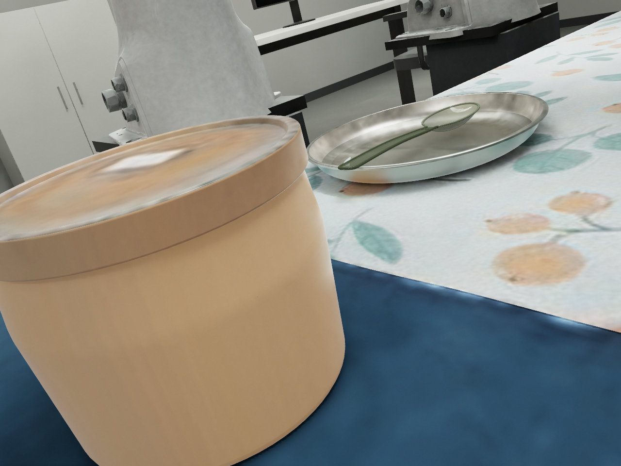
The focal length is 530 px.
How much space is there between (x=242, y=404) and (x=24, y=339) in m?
0.048

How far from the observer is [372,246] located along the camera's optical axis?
21.2 cm

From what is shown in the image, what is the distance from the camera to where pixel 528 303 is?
0.153m

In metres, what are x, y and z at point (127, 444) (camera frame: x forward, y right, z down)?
(0.118, -0.041, 0.047)

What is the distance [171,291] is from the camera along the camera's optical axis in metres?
0.103

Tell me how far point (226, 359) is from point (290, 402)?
23 millimetres

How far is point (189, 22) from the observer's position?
0.476m

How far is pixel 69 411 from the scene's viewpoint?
0.121 metres

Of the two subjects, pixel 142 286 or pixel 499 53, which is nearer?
pixel 142 286

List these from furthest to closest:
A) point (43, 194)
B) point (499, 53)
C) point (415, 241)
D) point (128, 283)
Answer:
point (499, 53)
point (415, 241)
point (43, 194)
point (128, 283)

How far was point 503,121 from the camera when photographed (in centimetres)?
32.5

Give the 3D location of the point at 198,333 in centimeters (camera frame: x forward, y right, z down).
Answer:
(10.7, -2.2, 2.0)

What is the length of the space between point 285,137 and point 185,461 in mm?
76

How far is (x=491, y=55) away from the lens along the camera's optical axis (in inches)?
29.74

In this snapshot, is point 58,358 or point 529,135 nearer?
point 58,358

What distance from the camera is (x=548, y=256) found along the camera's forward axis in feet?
0.568

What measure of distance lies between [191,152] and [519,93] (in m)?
0.249
